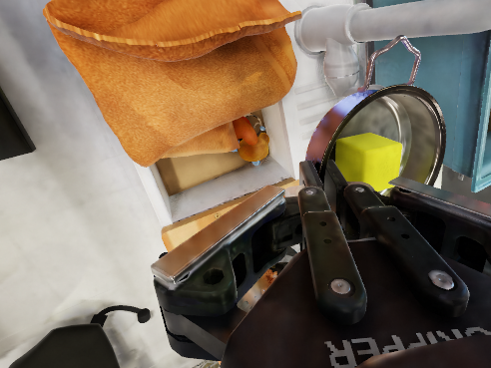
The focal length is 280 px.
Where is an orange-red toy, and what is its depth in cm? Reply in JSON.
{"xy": [240, 125], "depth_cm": 34.7}
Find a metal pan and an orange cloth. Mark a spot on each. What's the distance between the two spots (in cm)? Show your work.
Metal pan: at (385, 110), depth ≈ 19.3 cm
Orange cloth: at (159, 30), depth ≈ 20.0 cm
Gap across the image ≈ 16.8 cm
Depth gap = 20.0 − 19.3 = 0.7 cm
Distance = √(gap across the image² + depth gap²) = √(16.8² + 0.7²) = 16.8 cm
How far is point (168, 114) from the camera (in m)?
0.246
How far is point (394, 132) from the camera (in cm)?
20.4
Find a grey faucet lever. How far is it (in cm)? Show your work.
Pixel: (340, 66)
Edge pixels: (341, 43), (341, 96)
Span in the image = 96 − 43 = 53 px
Physical span ≈ 4.8 cm
Depth = focal length × physical span / span in the image = 280 × 4.8 / 53 = 25.4 cm
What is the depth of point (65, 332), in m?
0.743
